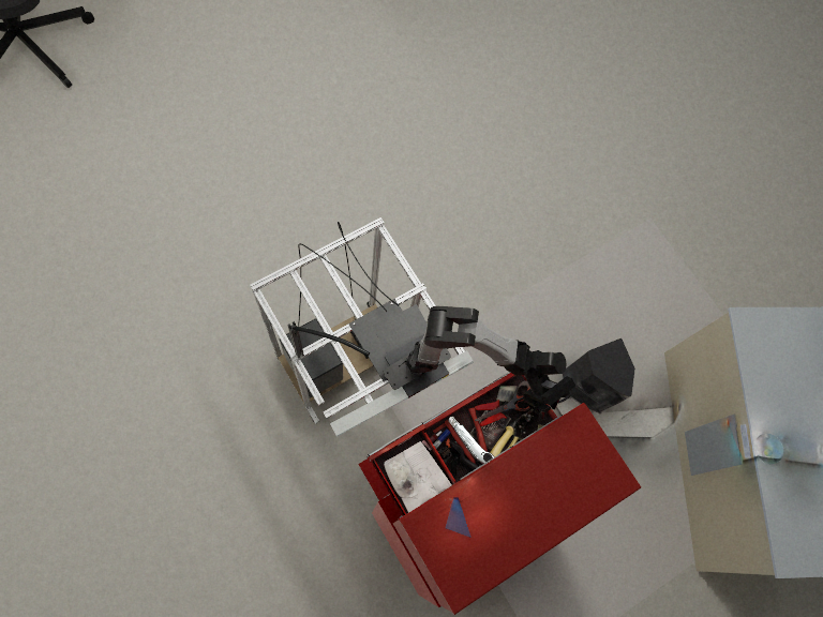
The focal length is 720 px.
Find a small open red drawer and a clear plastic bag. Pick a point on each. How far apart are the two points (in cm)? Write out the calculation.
Small open red drawer: at (390, 448), depth ≈ 196.2 cm
Clear plastic bag: at (408, 485), depth ≈ 195.5 cm
Gap in the image plane ≈ 11.2 cm
Depth gap = 196.2 − 195.5 = 0.7 cm
Total distance = √(gap in the image plane² + depth gap²) = √(11.2² + 0.7²) = 11.2 cm
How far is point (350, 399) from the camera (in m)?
2.101
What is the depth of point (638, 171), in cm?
344.4
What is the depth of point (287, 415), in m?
2.941
